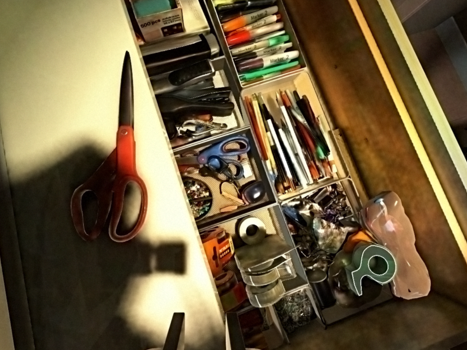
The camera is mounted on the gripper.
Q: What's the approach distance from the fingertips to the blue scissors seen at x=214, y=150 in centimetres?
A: 25.2 cm.
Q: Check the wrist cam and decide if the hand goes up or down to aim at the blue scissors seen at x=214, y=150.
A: Up.
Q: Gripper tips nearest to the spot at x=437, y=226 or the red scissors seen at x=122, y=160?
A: The red scissors seen at x=122, y=160.
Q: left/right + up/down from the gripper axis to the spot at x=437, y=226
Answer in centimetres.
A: Right 35.4 cm and up 3.0 cm.
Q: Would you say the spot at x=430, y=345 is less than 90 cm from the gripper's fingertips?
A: Yes.
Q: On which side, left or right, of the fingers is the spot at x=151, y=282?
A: Left.
